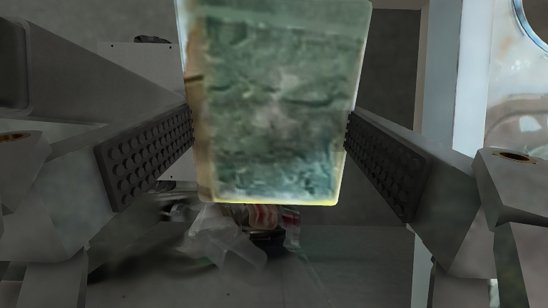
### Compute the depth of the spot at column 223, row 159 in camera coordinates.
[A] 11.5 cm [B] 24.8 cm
[A]

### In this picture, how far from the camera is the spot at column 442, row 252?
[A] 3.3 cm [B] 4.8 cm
[B]

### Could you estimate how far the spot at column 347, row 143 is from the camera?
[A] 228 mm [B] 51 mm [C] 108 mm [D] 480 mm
[C]

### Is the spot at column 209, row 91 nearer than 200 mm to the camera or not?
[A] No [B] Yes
[B]

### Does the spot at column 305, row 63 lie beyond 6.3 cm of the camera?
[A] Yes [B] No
[A]

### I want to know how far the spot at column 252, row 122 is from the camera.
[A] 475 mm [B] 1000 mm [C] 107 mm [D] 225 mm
[C]

